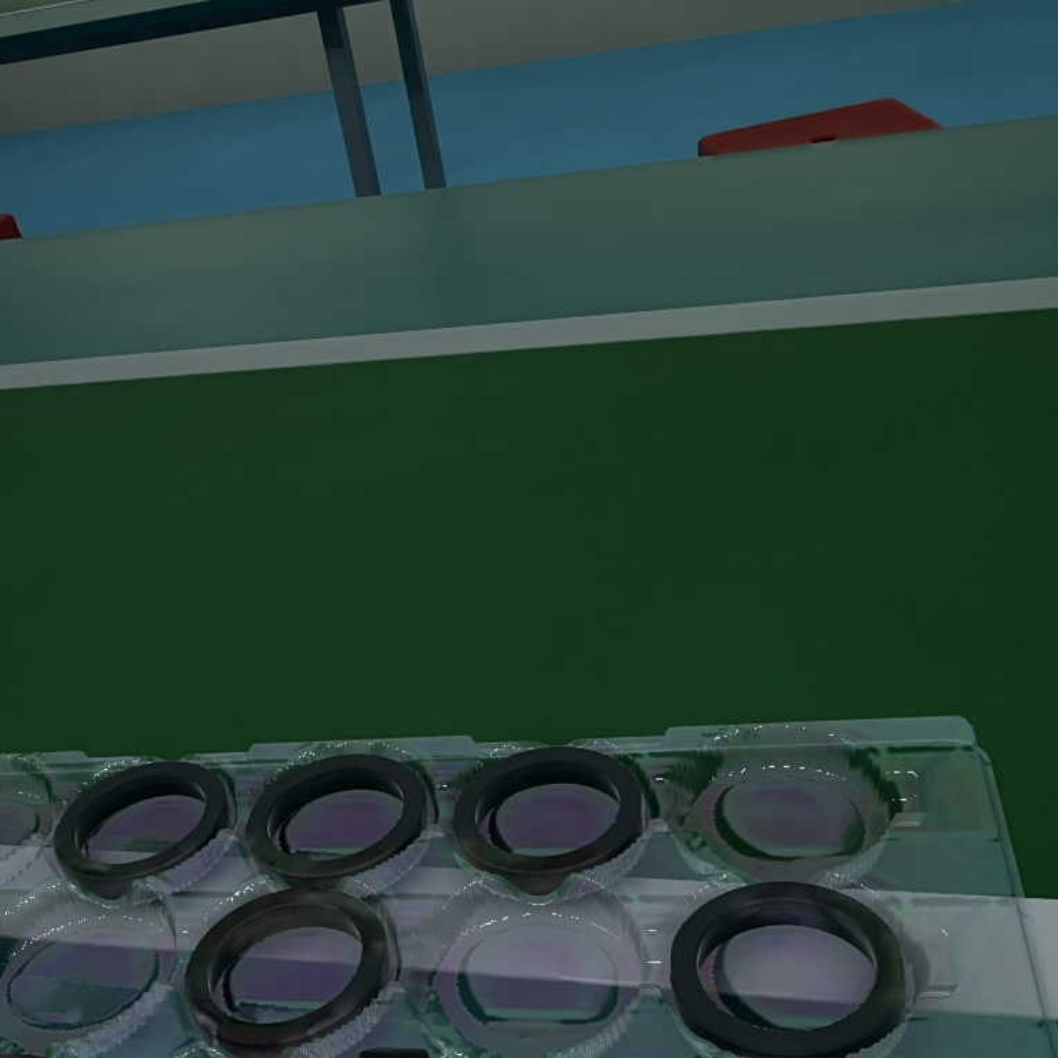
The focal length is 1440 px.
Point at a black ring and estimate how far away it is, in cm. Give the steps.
Position in the image: (704, 926)
Edge pixels: (669, 969), (904, 969)
Apparent size = 904 − 669 = 235 px
Actual size ≈ 5.5 cm
Distance from the camera = focal length × actual size ÷ apparent size = 1440 × 5.5 ÷ 235 = 33.7 cm
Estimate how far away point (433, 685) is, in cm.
51.3
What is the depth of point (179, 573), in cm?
62.7
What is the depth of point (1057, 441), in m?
0.576
